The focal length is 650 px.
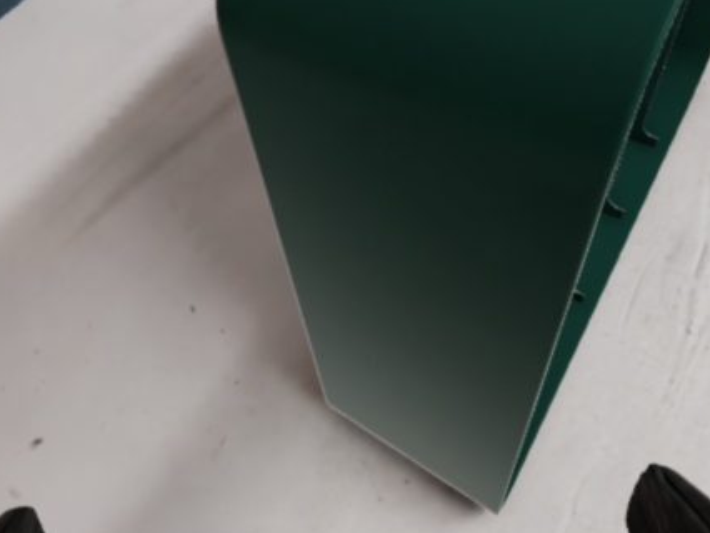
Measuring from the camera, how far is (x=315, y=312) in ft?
0.704

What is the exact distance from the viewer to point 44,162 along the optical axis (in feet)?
1.302

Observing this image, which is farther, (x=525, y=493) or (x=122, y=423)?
(x=122, y=423)

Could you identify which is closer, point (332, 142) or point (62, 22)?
point (332, 142)

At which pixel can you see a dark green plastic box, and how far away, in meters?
[382,12], 0.114 meters

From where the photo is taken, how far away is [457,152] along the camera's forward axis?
12.0cm

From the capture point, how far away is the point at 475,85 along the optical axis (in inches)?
4.29

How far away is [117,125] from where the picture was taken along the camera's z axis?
41.3 centimetres

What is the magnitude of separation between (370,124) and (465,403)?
0.099m

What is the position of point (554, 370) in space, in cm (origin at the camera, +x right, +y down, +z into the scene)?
(9.3, 5.0, 30.9)

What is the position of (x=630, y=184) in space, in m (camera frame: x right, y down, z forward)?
(0.152, -0.044, 0.373)

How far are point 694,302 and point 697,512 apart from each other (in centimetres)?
27.5

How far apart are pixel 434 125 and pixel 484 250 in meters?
0.030

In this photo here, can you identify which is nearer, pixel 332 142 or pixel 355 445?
pixel 332 142

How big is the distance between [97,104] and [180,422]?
9.23 inches

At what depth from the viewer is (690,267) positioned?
34.3 cm

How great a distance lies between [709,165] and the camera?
15.05 inches

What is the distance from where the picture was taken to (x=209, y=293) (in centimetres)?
34.0
